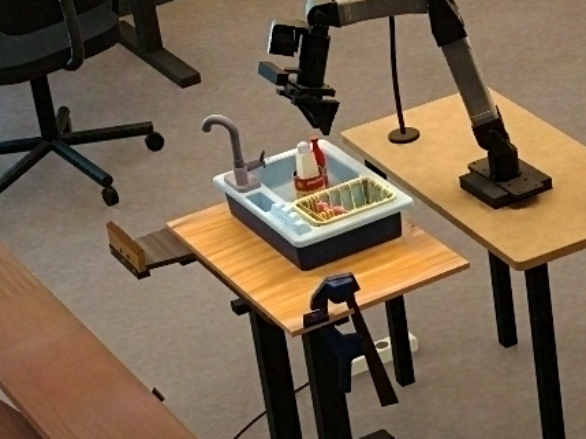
Input: For this photo, is the spot at pixel (41, 70) or the spot at pixel (529, 231) closer to the camera?
[A] the spot at pixel (529, 231) [B] the spot at pixel (41, 70)
Output: A
Input: How far away does the light blue toy sink seen at (306, 248) sit from the point where this was shot?
[A] 421 cm [B] 126 cm [C] 69 cm [D] 231 cm
Output: A
Input: Compute the depth of the gray faucet spout seen at (236, 149) in camera coordinates.
[A] 3585 cm [B] 438 cm [C] 1779 cm [D] 882 cm
Output: B
